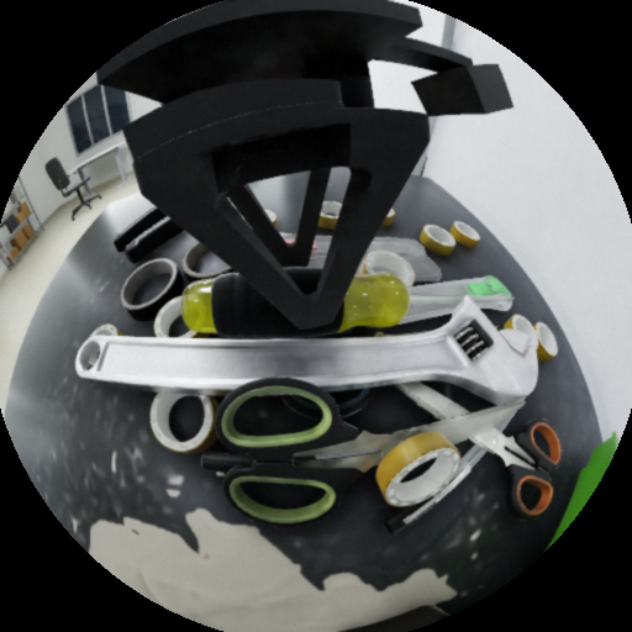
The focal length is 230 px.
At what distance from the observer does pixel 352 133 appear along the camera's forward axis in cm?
3.4

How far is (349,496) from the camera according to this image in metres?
0.079

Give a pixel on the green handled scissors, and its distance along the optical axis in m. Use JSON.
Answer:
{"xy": [328, 430], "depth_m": 0.077}

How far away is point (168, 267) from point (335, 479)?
0.172 metres

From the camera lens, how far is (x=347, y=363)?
3.86 inches

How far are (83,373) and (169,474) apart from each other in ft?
0.242

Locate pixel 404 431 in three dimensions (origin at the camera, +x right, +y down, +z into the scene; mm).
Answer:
(37, 48, 82)

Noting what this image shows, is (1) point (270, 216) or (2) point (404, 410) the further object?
(1) point (270, 216)

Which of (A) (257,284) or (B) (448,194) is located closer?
(A) (257,284)

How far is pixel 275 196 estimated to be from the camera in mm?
228

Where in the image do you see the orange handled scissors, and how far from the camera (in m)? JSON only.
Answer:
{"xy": [521, 444], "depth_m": 0.075}

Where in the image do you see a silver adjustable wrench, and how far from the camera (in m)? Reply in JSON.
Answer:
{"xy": [509, 362], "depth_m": 0.094}

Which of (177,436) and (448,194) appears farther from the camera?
(448,194)

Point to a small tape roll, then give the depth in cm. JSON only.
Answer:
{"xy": [447, 247], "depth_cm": 17.7}

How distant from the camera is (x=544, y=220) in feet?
0.494

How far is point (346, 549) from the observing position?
0.204ft

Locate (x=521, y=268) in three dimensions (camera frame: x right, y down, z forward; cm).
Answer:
(26.1, -6.0, 20.0)

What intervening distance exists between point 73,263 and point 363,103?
33.5 centimetres

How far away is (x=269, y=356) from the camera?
0.320 feet

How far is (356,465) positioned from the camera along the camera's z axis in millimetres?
77

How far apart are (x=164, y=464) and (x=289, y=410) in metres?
0.073
